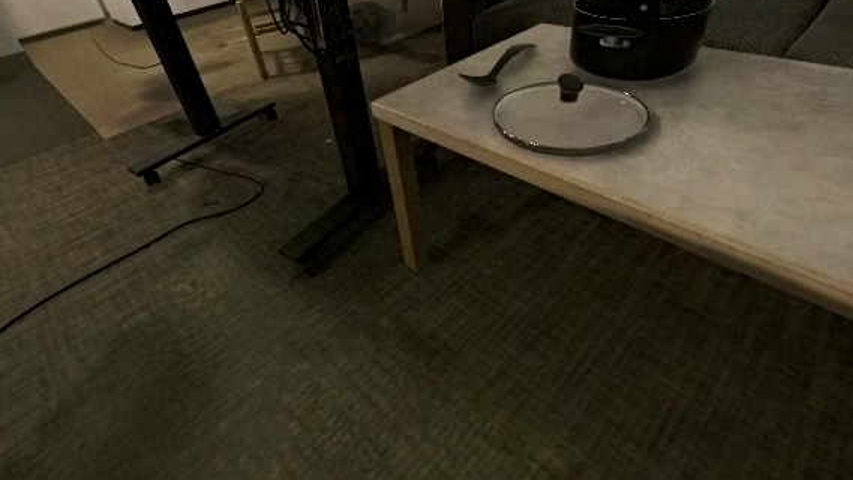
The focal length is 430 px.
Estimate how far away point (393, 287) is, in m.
1.032
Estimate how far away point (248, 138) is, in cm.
174.6
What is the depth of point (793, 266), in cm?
41.1
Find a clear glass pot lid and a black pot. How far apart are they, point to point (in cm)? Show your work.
Clear glass pot lid: at (577, 122), depth: about 61.2 cm
Black pot: at (631, 50), depth: about 71.5 cm
Offset across the image: about 19.0 cm
Depth offset = 71.5 - 61.2 = 10.3 cm
Total distance = sqrt(offset across the image^2 + depth offset^2) = sqrt(19.0^2 + 10.3^2) = 21.6 cm
